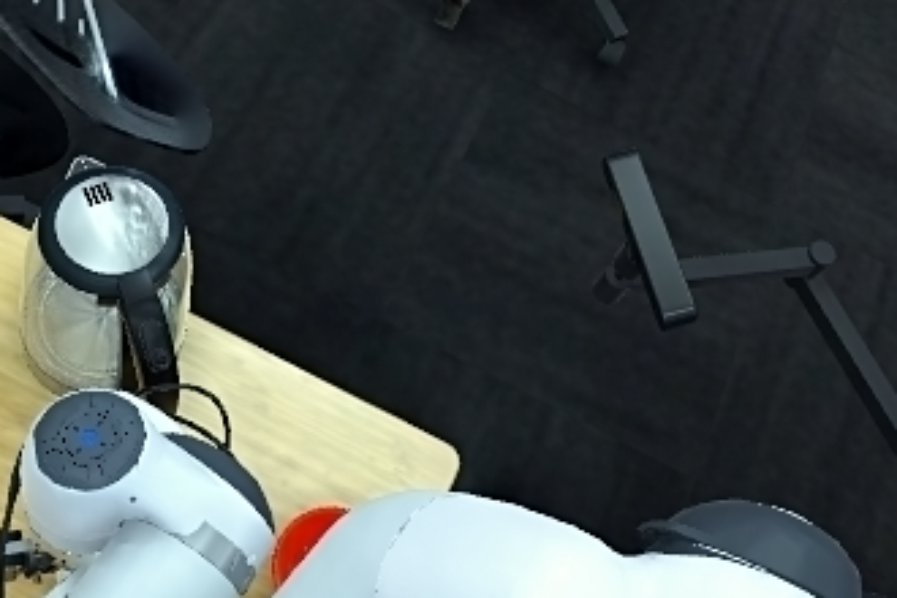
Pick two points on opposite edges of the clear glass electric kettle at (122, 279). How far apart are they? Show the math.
True size ≈ 14.2 cm
Edges: (21, 273), (190, 284)
Apparent size = √((190 − 21)² + (284 − 273)²) = 169 px
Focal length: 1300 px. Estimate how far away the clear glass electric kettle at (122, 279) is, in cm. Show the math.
Depth = focal length × true size / apparent size = 1300 × 14.2 / 169 = 109.2 cm
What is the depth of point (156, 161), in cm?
228.0
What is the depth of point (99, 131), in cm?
227.9
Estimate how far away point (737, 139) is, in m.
2.649
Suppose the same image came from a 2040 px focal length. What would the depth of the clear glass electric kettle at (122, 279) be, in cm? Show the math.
Depth = focal length × true size / apparent size = 2040 × 14.2 / 169 = 171.4 cm
